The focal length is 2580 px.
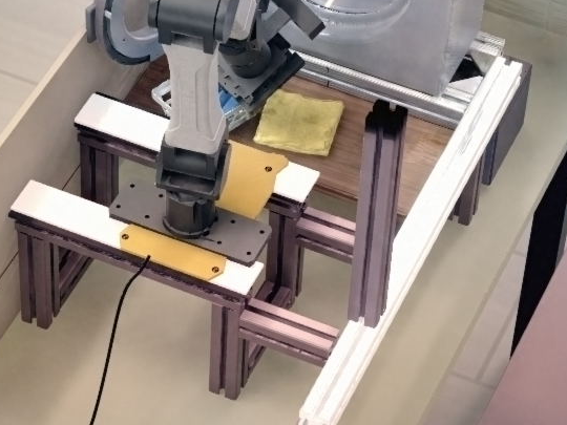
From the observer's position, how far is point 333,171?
344.7 centimetres

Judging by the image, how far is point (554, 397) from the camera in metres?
3.37

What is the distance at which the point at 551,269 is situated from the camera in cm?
415.7

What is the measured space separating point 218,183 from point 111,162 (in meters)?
0.32

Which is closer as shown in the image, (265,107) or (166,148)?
(166,148)

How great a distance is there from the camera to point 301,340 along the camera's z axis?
319.8 centimetres

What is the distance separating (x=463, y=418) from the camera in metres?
4.28

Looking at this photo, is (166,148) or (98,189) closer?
(166,148)

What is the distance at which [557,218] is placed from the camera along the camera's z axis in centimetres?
407.3

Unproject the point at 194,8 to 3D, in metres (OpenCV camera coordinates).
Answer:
(-0.101, -0.231, 2.926)

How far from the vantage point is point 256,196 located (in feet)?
10.73

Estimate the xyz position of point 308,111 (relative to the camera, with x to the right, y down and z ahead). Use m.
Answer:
(0.034, -0.137, 3.511)

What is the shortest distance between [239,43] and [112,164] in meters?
0.33

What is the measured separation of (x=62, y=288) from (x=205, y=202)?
0.33 meters

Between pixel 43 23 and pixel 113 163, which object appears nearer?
pixel 113 163

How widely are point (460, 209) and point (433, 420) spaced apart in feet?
2.63

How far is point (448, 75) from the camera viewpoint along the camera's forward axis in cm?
349.7
